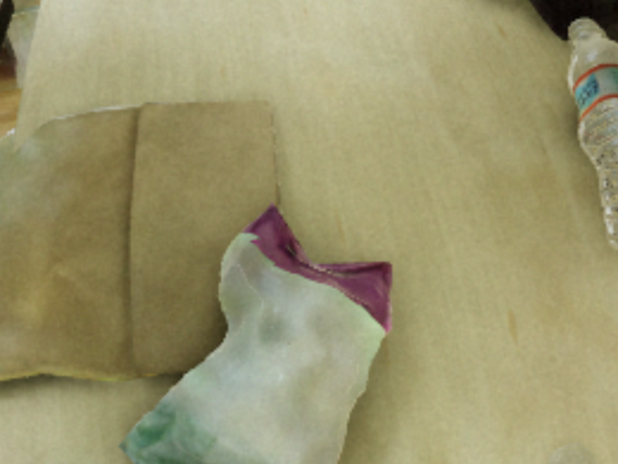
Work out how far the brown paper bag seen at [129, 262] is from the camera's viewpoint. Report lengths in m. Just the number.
0.276

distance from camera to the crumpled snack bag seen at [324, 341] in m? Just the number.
0.205

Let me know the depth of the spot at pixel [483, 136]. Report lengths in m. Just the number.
0.348

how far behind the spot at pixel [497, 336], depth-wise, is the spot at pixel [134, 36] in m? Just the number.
0.078

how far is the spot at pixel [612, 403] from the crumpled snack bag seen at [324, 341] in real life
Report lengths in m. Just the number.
0.188

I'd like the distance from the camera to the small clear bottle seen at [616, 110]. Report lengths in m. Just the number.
0.314

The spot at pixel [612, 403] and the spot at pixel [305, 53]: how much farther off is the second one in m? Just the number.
0.095

